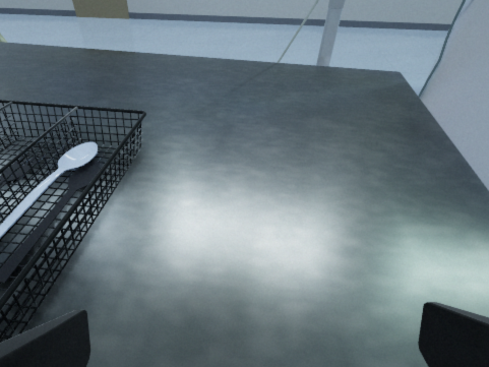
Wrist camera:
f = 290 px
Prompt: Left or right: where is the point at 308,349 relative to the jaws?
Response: Right.

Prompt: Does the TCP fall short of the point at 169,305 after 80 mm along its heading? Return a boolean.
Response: True

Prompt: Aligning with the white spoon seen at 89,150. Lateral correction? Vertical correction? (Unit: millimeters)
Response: Left by 162 mm / up by 17 mm.

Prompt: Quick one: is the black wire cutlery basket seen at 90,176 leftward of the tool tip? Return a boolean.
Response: True

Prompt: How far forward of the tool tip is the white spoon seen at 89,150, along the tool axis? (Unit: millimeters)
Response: 265 mm.

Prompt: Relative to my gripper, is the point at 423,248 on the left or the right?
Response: Right.

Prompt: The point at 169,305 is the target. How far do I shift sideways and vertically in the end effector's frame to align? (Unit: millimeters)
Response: Left by 46 mm / down by 75 mm.

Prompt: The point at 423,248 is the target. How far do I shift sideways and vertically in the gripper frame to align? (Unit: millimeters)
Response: Right by 161 mm / down by 53 mm.

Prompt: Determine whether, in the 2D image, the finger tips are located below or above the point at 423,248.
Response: Below.

